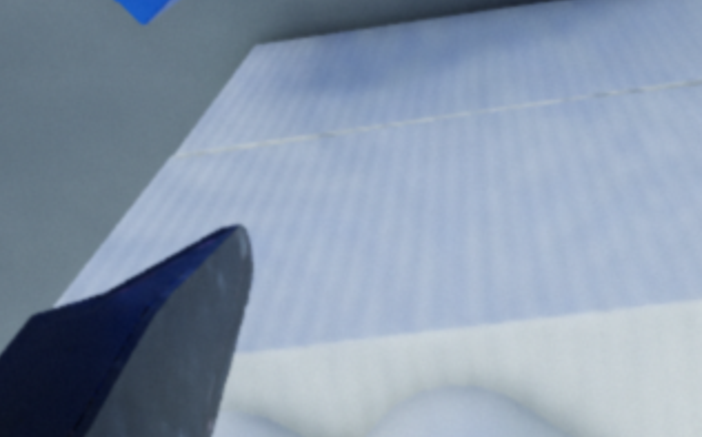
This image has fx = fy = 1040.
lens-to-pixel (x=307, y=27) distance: 508 mm
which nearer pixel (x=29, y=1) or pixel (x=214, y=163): Pixel (x=214, y=163)
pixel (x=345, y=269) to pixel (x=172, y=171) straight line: 121 mm
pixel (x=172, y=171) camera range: 367 mm
